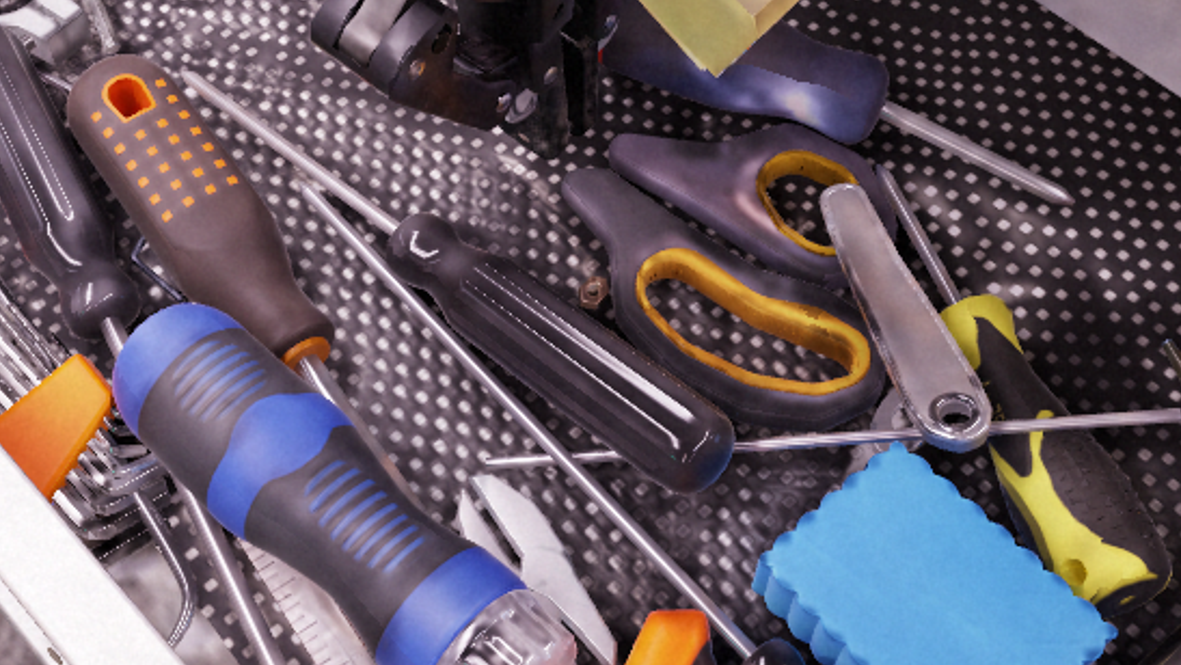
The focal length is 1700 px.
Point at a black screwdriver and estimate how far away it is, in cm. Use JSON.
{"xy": [635, 426], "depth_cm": 39.1}
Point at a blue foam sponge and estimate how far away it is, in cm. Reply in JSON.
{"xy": [1000, 629], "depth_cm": 36.4}
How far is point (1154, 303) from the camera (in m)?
0.44
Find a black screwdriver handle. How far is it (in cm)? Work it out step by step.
Position in the image: (1, 117)
Edges: (4, 210), (86, 170)
Apparent size = √((86 - 4)² + (210 - 170)²) = 91 px
True size ≈ 2.4 cm
Depth = focal length · true size / apparent size = 1700 · 2.4 / 91 = 44.8 cm
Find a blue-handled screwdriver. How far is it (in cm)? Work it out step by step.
Position in the image: (309, 473)
Edges: (296, 572), (388, 474)
Apparent size = √((388 - 296)² + (572 - 474)²) = 134 px
True size ≈ 3.0 cm
Depth = focal length · true size / apparent size = 1700 · 3.0 / 134 = 38.1 cm
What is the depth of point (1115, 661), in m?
0.39
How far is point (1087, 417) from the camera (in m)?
0.39
